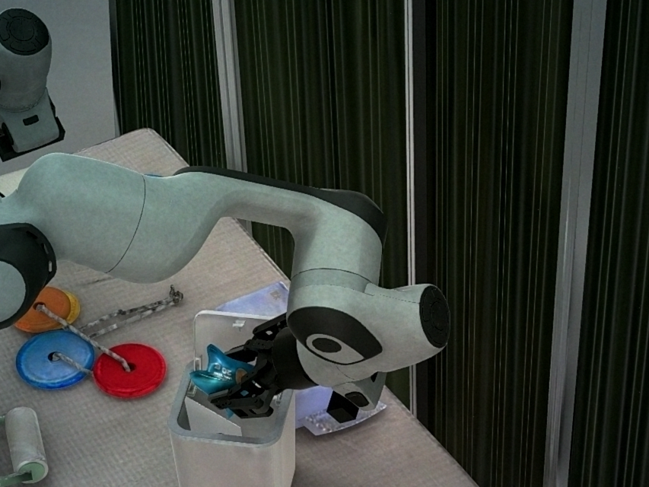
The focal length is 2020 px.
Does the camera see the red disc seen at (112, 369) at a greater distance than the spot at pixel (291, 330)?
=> Yes.
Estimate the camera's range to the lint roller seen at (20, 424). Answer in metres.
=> 2.62 m.
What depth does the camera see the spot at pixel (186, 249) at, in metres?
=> 2.07 m.
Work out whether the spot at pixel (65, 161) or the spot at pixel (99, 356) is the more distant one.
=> The spot at pixel (99, 356).
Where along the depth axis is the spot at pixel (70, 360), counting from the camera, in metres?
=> 2.75 m.
